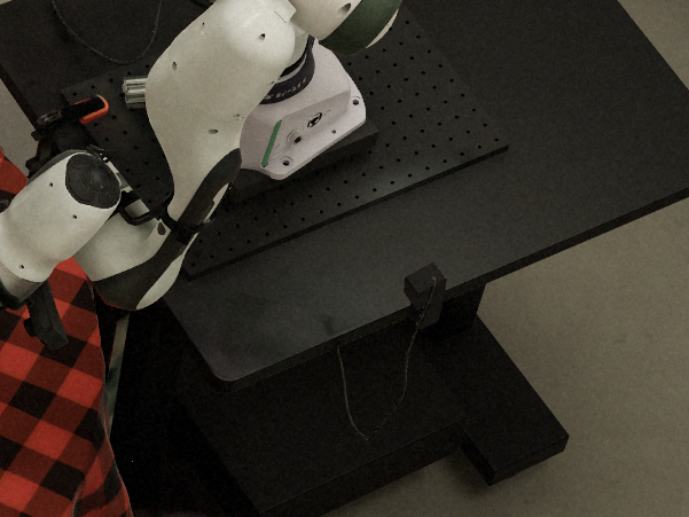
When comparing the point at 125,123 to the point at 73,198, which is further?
the point at 125,123

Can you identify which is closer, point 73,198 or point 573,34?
point 73,198

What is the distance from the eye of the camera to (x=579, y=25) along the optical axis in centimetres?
475.3

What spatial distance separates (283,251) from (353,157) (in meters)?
0.163

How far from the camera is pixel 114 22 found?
4634mm

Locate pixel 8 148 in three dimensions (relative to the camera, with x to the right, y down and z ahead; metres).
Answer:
(-0.482, -0.158, 5.441)

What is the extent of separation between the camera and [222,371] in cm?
435.4

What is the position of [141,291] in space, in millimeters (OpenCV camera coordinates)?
(-218, 36, 4067)

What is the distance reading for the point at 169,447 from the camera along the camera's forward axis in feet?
16.689

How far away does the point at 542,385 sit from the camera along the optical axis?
534.8 cm

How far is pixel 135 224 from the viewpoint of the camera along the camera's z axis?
4.068m

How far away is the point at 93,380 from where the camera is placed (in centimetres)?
432.6

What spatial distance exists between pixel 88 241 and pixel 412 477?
4.105 ft

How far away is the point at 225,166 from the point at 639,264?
5.384 ft

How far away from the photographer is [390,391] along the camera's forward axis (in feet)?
16.701

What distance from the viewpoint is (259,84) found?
12.729 feet

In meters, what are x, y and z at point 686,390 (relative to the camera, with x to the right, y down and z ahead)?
(0.485, 0.187, 5.384)

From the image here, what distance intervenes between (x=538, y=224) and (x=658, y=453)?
0.845 metres

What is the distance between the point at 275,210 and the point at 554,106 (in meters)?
0.406

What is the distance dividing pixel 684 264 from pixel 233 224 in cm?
122.4
